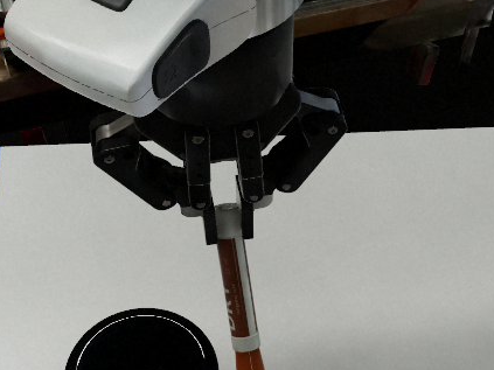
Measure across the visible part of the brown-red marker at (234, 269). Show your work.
True span ≈ 9.3 cm
Edges: (224, 203), (247, 351)
Apparent span = sqrt((247 - 224)^2 + (351 - 203)^2) = 150 px
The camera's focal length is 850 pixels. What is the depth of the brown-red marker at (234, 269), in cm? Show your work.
Distance = focal length * true span / apparent span = 850 * 9.3 / 150 = 52.7 cm
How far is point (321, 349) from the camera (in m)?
0.696
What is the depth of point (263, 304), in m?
0.712
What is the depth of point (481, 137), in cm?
82.0
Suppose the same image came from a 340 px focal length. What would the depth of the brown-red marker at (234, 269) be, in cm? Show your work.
Distance = focal length * true span / apparent span = 340 * 9.3 / 150 = 21.1 cm
